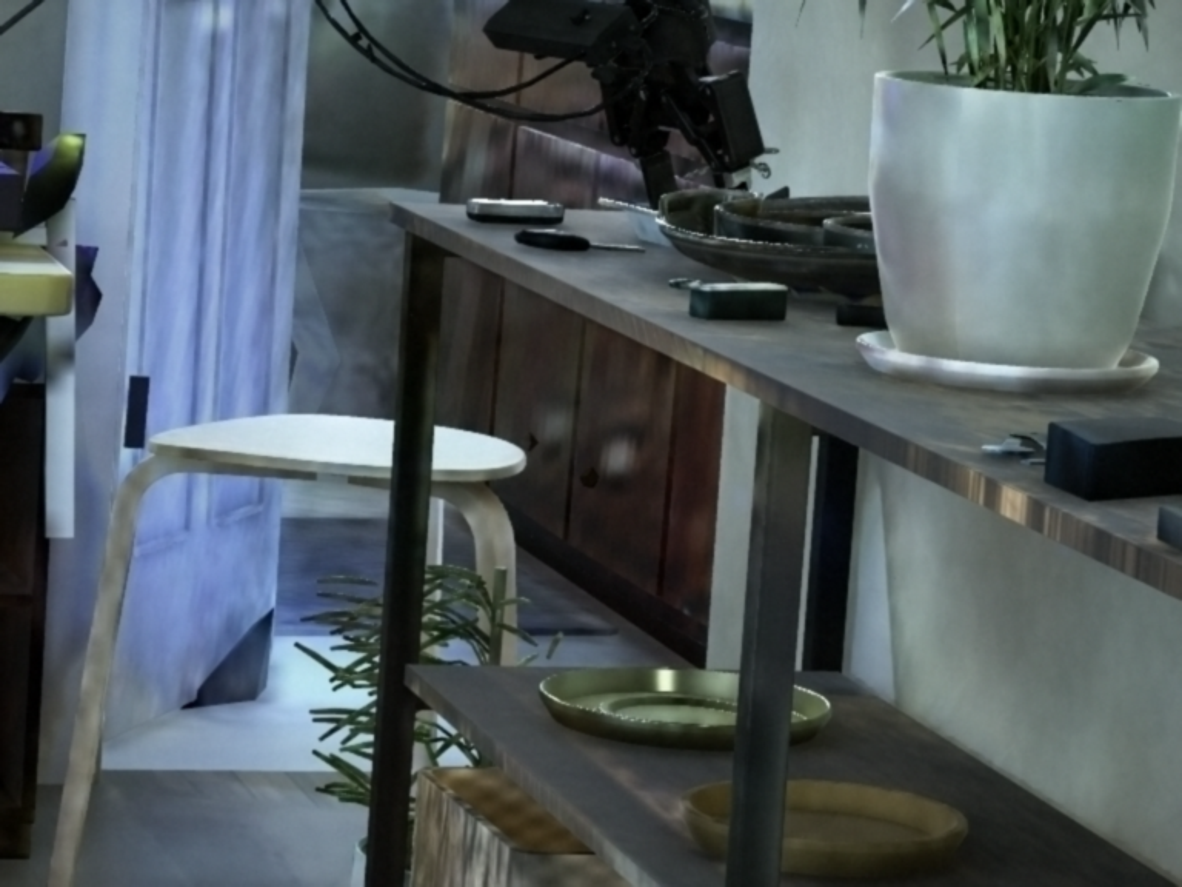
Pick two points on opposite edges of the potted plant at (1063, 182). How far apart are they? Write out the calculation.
Physical size ≈ 16.5 cm
Edge pixels: (869, 171), (1172, 189)
Size in the image = √((1172 - 869)² + (189 - 171)²) = 304 px
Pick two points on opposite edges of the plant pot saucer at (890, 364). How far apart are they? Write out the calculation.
Physical size ≈ 15.9 cm
Edge pixels: (860, 353), (1149, 377)
Size in the image = √((1149 - 860)² + (377 - 353)²) = 290 px
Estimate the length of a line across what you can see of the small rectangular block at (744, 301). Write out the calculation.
Physical size ≈ 5.9 cm
Edge pixels: (689, 299), (786, 304)
Size in the image = √((786 - 689)² + (304 - 299)²) = 97 px
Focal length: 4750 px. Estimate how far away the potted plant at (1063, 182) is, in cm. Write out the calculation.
Depth = focal length × physical size / size in the image = 4750 × 16.5 / 304 = 257.8 cm
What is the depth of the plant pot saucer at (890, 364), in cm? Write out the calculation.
Depth = focal length × physical size / size in the image = 4750 × 15.9 / 290 = 260.4 cm
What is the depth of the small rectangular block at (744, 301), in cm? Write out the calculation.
Depth = focal length × physical size / size in the image = 4750 × 5.9 / 97 = 288.9 cm
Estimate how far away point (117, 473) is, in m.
4.907
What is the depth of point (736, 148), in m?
3.160
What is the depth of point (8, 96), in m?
4.827
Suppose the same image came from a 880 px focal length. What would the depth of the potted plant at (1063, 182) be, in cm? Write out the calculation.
Depth = focal length × physical size / size in the image = 880 × 16.5 / 304 = 47.8 cm
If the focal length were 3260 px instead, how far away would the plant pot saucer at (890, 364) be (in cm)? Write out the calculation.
Depth = focal length × physical size / size in the image = 3260 × 15.9 / 290 = 178.7 cm
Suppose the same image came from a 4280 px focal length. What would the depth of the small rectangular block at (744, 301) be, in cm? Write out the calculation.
Depth = focal length × physical size / size in the image = 4280 × 5.9 / 97 = 260.3 cm
